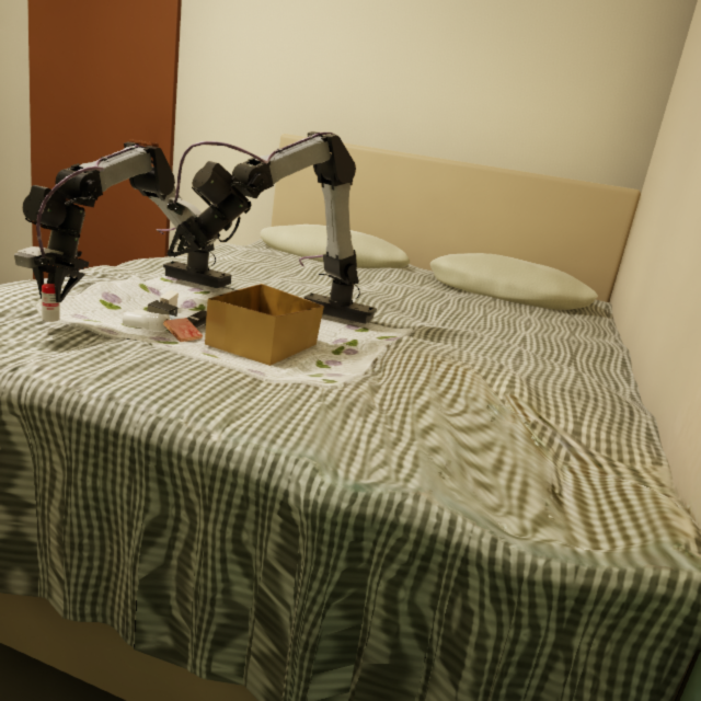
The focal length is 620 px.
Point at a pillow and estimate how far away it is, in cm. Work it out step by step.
Pixel: (505, 279)
Edges: (431, 261), (595, 299)
Size in the image = sqrt((595 - 431)^2 + (299 - 261)^2) = 168 px
Actual size: about 62.8 cm
Depth = focal length * actual size / size in the image = 620 * 62.8 / 168 = 231.8 cm
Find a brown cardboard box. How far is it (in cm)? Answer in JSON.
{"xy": [242, 330], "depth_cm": 138.2}
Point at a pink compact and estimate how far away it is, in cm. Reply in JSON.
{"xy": [177, 325], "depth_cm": 147.7}
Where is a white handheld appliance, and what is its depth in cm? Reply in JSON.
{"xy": [149, 322], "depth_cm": 148.9}
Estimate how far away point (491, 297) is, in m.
2.29
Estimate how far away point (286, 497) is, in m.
0.94
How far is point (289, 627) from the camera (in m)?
0.99
